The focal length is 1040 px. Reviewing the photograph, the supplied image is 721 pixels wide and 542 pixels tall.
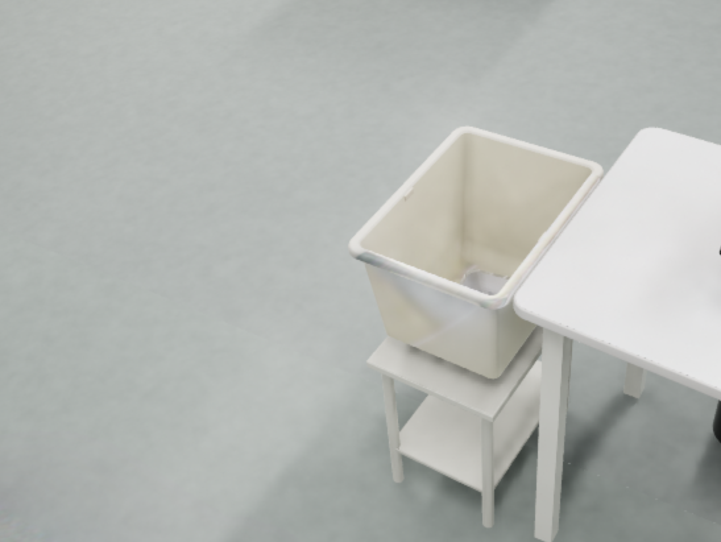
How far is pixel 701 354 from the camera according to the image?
1704 millimetres

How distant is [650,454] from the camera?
2.473m

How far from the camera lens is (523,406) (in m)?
2.439

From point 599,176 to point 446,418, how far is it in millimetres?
703

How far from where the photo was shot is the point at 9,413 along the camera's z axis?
2.736 m

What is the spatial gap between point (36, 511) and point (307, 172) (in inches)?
55.91

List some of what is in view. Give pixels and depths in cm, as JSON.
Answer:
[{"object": "beige dustbin", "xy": [518, 193], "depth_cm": 221.6}]

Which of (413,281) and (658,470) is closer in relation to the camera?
(413,281)

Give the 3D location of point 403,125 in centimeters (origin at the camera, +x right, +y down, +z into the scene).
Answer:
(14.7, -49.3, 353.1)

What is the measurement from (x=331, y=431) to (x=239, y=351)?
392mm

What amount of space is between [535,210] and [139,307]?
1.301 metres

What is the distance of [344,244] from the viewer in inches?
122.58

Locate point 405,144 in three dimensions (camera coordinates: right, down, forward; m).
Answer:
(0.149, -0.421, 3.454)

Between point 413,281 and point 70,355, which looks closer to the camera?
point 413,281

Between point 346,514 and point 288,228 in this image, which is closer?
point 346,514

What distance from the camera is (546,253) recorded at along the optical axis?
190.9cm

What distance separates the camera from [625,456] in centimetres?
247.3

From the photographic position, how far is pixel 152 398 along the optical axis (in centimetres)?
273.0
